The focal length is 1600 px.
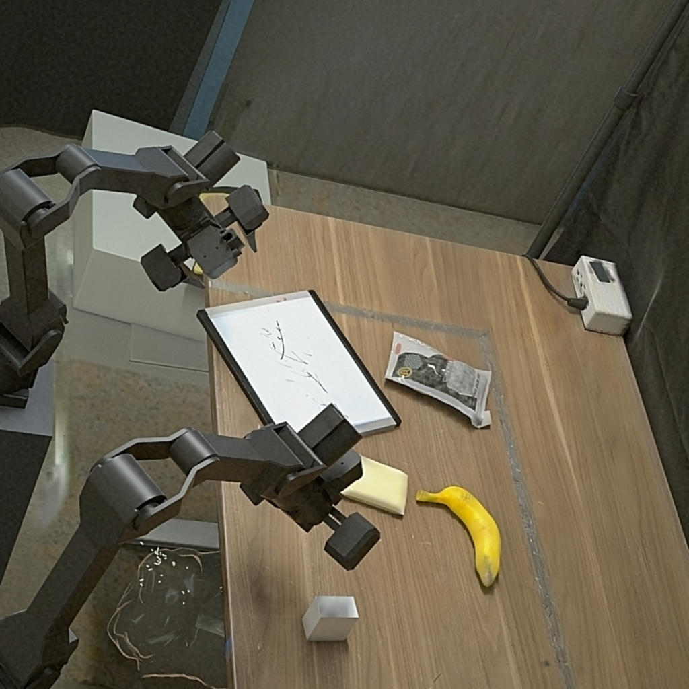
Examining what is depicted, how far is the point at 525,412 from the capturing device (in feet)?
8.191

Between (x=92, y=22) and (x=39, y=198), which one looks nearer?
(x=39, y=198)

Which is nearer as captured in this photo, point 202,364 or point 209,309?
point 209,309

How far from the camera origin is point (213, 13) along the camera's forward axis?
3.681 m

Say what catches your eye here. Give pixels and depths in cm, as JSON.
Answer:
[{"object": "package", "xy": [445, 377], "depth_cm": 241.5}, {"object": "yellow banana", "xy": [459, 504], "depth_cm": 227.6}, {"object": "block", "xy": [328, 617], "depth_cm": 202.2}, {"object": "white power strip box", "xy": [594, 299], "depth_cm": 267.5}]

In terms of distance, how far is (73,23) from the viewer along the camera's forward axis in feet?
12.030

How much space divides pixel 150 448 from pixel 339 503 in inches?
24.33

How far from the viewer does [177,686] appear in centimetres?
297.0

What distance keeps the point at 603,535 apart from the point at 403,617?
0.394m

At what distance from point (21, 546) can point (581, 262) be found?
1.195 metres

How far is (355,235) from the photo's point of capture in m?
2.644

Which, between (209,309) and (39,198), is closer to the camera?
(39,198)

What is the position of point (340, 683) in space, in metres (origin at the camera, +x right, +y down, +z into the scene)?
(-0.005, 0.430, 2.028)

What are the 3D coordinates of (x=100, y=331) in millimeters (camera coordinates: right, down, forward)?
(-536, -29, 3513)

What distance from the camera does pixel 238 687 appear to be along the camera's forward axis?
6.465 ft

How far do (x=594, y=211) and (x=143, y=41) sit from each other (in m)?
1.361

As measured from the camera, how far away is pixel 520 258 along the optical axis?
2.760m

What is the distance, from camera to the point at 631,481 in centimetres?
247.3
